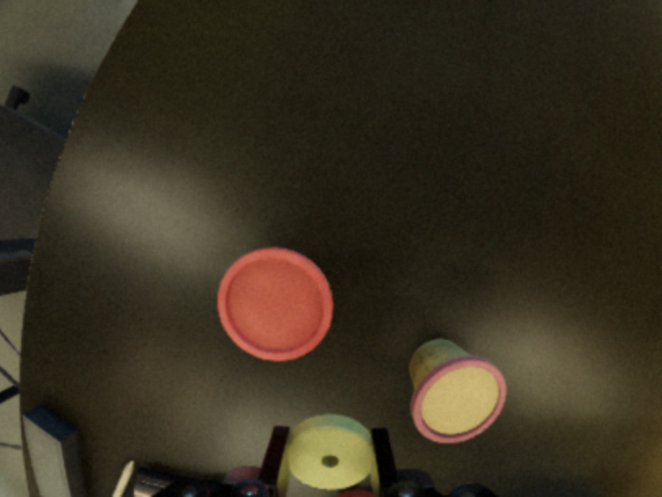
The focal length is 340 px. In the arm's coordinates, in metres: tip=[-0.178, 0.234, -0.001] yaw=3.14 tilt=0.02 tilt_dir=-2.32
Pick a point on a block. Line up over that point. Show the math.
Block: at (66, 460)
Spot straight below the gripper: (331, 368)
Gap right in the picture ≈ -0.238 m
Gap up in the picture ≈ -0.120 m
Picture right, in the arm's axes = (cos(yaw), sin(yaw)) = (cos(3.14), sin(3.14)) = (-1.000, 0.002)
Picture up, in the arm's axes = (-sin(yaw), cos(yaw)) = (-0.002, -1.000)
Move = gap right × picture right + gap up × picture up = -0.238 × (-1.000, 0.002) + (-0.120) × (-0.002, -1.000) = (0.238, 0.120) m
Target = tip + move = (-0.178, 0.234) + (0.238, 0.120) = (0.060, 0.354) m
Distance to move = √(0.238² + 0.120²) = 0.267 m
Already lined up (within 0.02 m)? 0.267 ≥ 0.02, so no
